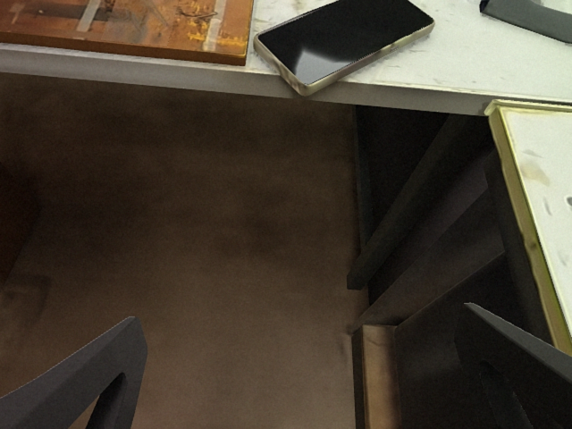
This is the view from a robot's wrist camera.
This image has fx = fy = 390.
Prompt: Pick the farther one: pixel column 392, row 180 or the black phone at column 320, row 34. Reply in plain English.
Response: Of pixel column 392, row 180 and the black phone at column 320, row 34, the camera is farther from pixel column 392, row 180.

Prompt: What depth does the camera see pixel column 293, row 84 at? Reply in plain English.
Response: From the lens, pixel column 293, row 84 is about 32 cm away.

Prompt: Give me the range from the camera to pixel column 134, row 12. Reply in plain English.
Response: From where the picture was taken, pixel column 134, row 12 is about 34 cm away.

Prompt: Compute the depth of pixel column 488, row 263 in camera coordinates. Reply in plain English.
Response: From the viewpoint of this photo, pixel column 488, row 263 is 52 cm away.

Prompt: Find the real distance, not the image one, between the black phone at column 320, row 34 and pixel column 223, row 30. Reply in plain English.
Response: The black phone at column 320, row 34 and pixel column 223, row 30 sit about 8 cm from each other.

Prompt: Tell me which of pixel column 23, row 221 and pixel column 223, row 30 sits nearer to the lens. Reply in plain English.
Response: In the depth comparison of pixel column 23, row 221 and pixel column 223, row 30, the closer one is pixel column 223, row 30.

Prompt: How far does pixel column 469, row 296 lie from the point of view of this shot? Reply in plain English.
Response: Pixel column 469, row 296 appears at a camera distance of 54 cm.

Prompt: What is the Euclidean distance between pixel column 293, row 84 and pixel column 134, row 12? Reply in plain English.
Response: The estimated distance from pixel column 134, row 12 to pixel column 293, row 84 is 15 cm.

